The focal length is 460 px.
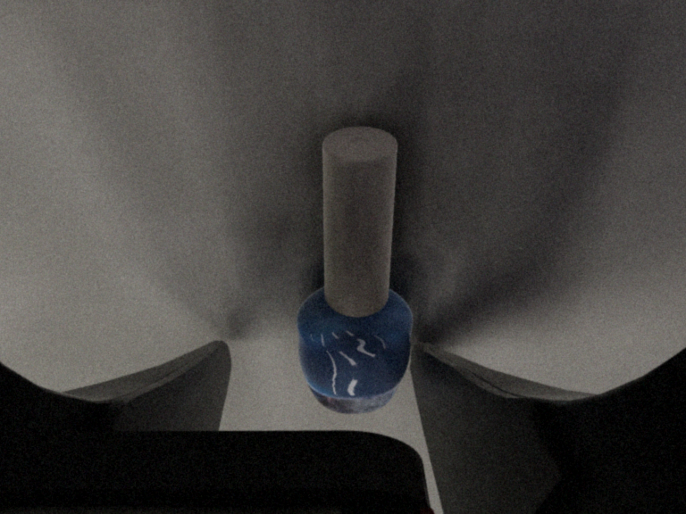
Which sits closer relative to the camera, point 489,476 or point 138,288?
point 489,476

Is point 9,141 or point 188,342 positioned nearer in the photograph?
point 9,141

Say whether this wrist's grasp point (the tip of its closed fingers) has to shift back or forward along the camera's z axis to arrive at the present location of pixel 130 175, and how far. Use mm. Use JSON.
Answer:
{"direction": "back", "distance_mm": 31}

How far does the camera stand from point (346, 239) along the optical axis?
0.322ft

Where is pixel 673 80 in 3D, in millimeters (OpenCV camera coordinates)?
(64, -34, 92)

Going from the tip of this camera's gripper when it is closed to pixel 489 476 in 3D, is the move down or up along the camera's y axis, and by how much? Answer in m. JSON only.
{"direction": "down", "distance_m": 0.019}

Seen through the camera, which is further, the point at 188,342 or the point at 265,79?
the point at 188,342

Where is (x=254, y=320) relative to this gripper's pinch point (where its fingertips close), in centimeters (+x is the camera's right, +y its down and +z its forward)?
(-2.2, -0.2, 0.6)

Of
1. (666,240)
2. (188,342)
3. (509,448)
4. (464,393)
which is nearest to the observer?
(509,448)

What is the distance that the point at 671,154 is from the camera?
10.3 cm

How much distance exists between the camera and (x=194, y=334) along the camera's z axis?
151 millimetres

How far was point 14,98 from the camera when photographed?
9.6cm

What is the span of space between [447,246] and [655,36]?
60mm

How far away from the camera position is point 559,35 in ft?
0.28

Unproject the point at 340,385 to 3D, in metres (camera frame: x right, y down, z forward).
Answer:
(-0.001, 0.037, 0.130)

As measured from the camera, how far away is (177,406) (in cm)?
9.2

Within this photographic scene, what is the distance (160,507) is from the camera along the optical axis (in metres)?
0.02

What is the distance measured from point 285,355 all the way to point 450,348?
0.06 metres

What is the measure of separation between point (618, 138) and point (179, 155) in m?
0.10

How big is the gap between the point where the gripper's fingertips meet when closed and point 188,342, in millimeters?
49

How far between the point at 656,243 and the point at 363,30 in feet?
0.30

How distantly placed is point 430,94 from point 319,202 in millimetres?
36

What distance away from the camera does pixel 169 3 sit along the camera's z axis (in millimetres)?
83

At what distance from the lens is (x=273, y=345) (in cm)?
15.4

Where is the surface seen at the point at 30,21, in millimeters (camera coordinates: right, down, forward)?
(-61, -46, 86)

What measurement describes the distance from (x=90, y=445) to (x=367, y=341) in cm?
9.7

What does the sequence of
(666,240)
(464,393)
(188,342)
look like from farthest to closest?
(188,342) → (666,240) → (464,393)
